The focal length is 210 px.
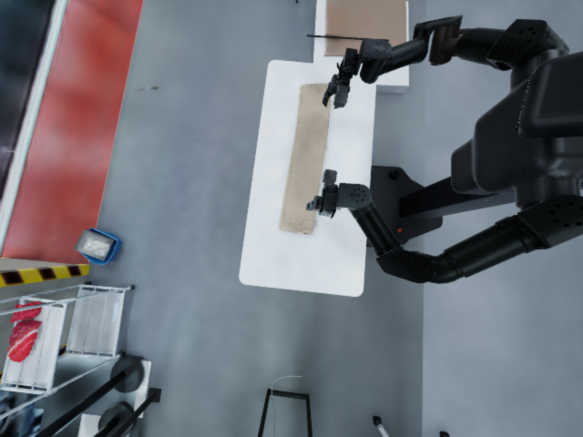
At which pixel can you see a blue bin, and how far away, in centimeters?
(117, 248), 178.5 centimeters

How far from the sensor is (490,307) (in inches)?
66.02

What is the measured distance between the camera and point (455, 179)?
76.7cm

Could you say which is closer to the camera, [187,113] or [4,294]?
[4,294]

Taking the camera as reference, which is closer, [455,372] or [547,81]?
[547,81]

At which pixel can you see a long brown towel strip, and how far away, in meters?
(300, 218), 1.006 meters

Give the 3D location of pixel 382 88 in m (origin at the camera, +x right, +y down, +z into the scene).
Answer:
(0.828, -1.186, 1.893)

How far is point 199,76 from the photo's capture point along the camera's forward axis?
6.613 ft

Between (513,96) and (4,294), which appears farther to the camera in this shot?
(4,294)

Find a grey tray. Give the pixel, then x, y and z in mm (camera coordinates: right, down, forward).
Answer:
[90, 234], at (-1672, 133, 1726)

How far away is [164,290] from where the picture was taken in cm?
176.3

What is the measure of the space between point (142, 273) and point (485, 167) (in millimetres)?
2281

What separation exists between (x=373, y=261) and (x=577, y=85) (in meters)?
1.51

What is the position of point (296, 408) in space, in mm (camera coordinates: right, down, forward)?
(39, 1485, 1621)

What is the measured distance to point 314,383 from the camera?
1.64m

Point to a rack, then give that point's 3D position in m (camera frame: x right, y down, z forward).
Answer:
[100, 323], at (-1.530, 0.843, 1.662)

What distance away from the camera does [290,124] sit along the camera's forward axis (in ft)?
3.55

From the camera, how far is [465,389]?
1.61 metres

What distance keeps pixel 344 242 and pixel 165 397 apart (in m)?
1.94

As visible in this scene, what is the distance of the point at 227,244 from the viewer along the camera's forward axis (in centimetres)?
179.9

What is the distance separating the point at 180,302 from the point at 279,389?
41.69 inches
